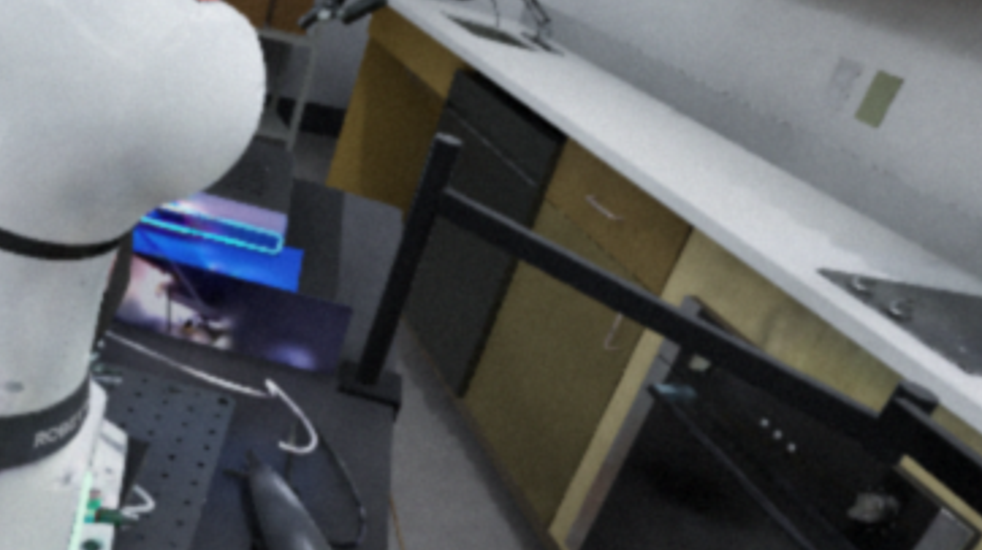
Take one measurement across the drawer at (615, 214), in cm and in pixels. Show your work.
True size: about 14.7 cm
Opposite edges: (596, 241), (637, 185)
Size in the image = sqrt((637 - 596)^2 + (241 - 185)^2) = 69 px
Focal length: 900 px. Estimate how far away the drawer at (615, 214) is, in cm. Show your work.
Depth = focal length * true size / size in the image = 900 * 14.7 / 69 = 191.7 cm
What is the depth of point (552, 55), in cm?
286.9
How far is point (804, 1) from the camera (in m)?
2.229
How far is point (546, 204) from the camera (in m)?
2.066
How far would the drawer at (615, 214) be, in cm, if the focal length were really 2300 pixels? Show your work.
Depth = focal length * true size / size in the image = 2300 * 14.7 / 69 = 490.0 cm
